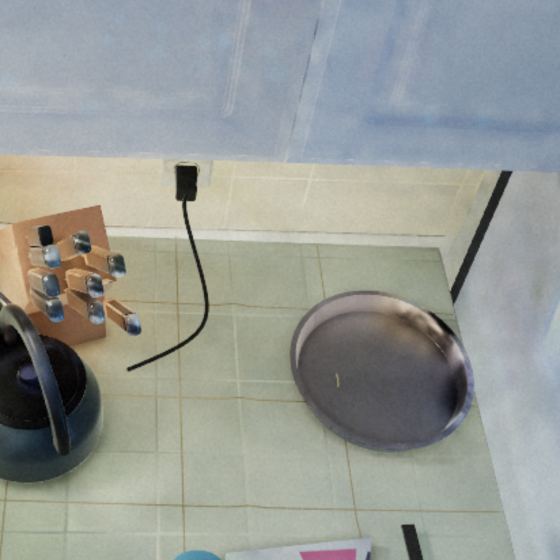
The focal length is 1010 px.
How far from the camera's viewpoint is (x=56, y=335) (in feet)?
4.288

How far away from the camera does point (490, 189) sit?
149.9 cm

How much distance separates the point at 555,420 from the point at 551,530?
5.29 inches

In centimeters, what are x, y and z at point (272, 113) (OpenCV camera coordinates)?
(-0.7, -15.0, 90.7)

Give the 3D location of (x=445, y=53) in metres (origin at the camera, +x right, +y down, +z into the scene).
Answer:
(0.141, -0.194, 0.873)

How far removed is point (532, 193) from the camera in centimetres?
130.7

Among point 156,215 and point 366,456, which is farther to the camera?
point 156,215

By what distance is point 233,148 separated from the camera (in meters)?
0.937

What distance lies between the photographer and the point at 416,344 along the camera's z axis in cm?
143.4

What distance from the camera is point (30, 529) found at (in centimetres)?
117.0

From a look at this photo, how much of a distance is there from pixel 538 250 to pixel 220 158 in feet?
1.684

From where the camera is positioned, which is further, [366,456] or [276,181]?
[276,181]

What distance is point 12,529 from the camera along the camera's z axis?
45.92 inches

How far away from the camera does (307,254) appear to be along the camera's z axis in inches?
59.31

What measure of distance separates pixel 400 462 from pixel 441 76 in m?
0.592

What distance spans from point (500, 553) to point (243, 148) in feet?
2.085

